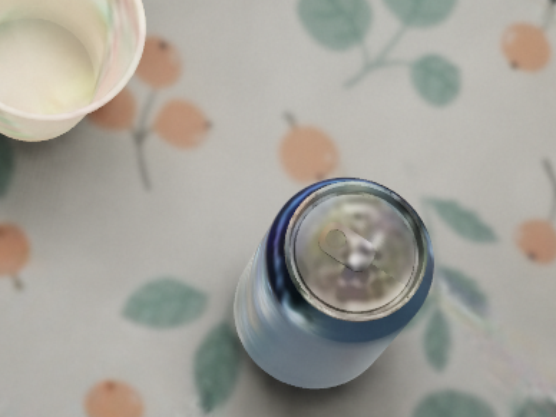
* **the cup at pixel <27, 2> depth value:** 1.4 m
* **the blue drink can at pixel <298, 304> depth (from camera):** 1.3 m
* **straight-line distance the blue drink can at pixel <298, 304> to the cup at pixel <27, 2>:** 0.2 m
